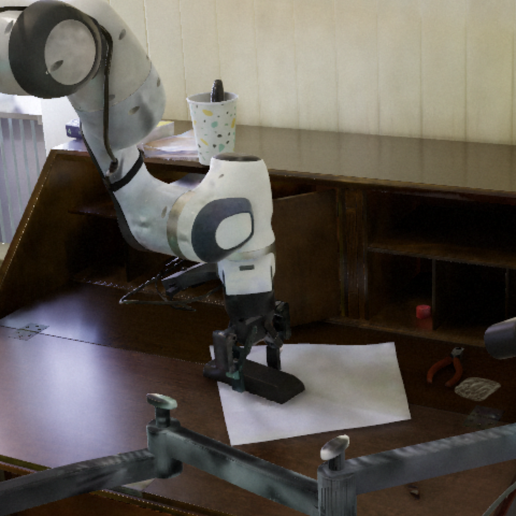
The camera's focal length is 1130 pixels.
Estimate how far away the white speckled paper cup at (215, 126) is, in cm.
188.3
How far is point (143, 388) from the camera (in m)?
1.71
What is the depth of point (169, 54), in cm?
224.7
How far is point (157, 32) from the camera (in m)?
2.25
